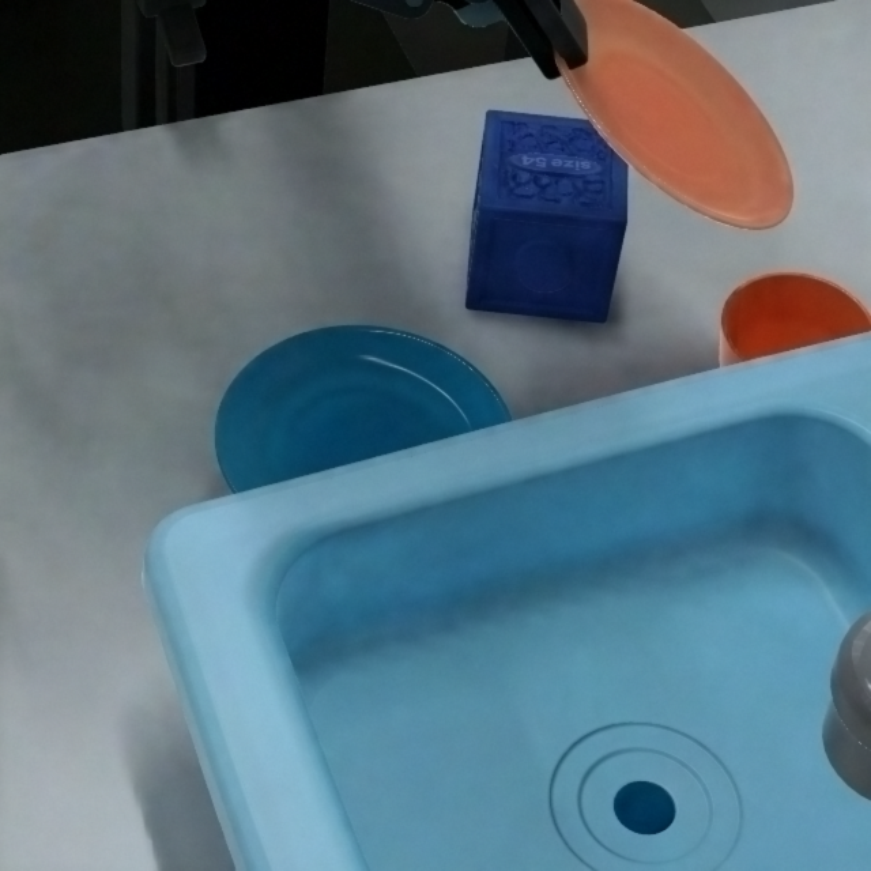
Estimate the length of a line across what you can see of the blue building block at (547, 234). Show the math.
Real size ≈ 7.4 cm
Opposite edges: (539, 316), (560, 117)
Size in the image = √((560 − 539)² + (316 − 117)²) = 200 px
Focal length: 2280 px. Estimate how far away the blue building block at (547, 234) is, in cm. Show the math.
Distance from the camera = focal length × real size ÷ size in the image = 2280 × 7.4 ÷ 200 = 84.4 cm
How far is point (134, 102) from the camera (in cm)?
96.5
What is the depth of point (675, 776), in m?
0.680
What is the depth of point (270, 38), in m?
1.138
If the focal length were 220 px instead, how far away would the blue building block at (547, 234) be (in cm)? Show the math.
Distance from the camera = focal length × real size ÷ size in the image = 220 × 7.4 ÷ 200 = 8.1 cm
